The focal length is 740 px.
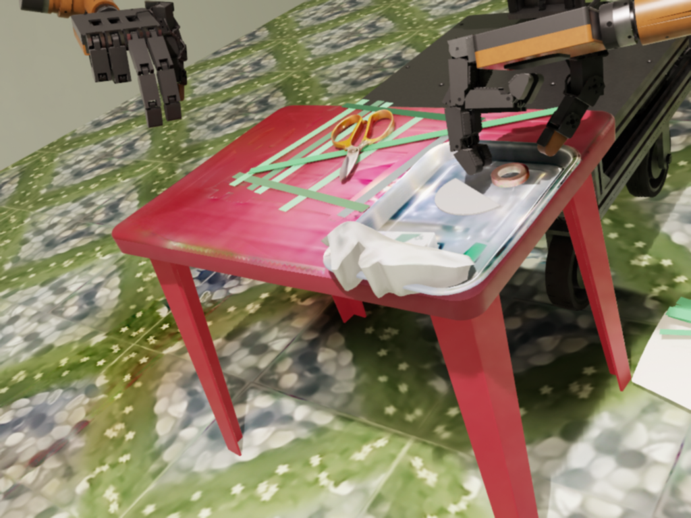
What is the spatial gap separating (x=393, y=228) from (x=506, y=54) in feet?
0.790

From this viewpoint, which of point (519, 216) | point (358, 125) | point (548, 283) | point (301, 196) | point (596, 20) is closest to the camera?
point (596, 20)

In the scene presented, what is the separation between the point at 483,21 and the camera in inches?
66.80

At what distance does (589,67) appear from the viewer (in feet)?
2.731

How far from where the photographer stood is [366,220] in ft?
2.898

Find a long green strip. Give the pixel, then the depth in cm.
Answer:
(281, 164), 112.1 cm

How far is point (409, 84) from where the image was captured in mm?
1495

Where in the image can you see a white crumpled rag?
(349, 256)

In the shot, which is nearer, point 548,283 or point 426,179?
point 426,179

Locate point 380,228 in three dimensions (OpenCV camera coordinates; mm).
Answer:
(43, -37, 887)

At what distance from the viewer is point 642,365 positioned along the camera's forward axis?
1.223 m

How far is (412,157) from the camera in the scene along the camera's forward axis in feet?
3.348

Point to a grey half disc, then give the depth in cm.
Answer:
(451, 197), 89.5 cm

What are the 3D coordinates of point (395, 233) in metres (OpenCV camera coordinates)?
(0.055, -0.029, 0.823)

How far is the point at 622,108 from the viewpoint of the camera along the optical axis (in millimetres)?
1162

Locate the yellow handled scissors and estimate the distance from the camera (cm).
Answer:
(346,165), 103.7 cm

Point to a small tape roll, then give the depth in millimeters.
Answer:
[522,167], 893 millimeters

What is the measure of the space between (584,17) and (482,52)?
103 millimetres

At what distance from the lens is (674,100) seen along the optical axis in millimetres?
1381

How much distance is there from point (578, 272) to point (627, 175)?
0.646 ft

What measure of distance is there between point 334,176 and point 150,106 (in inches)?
13.36
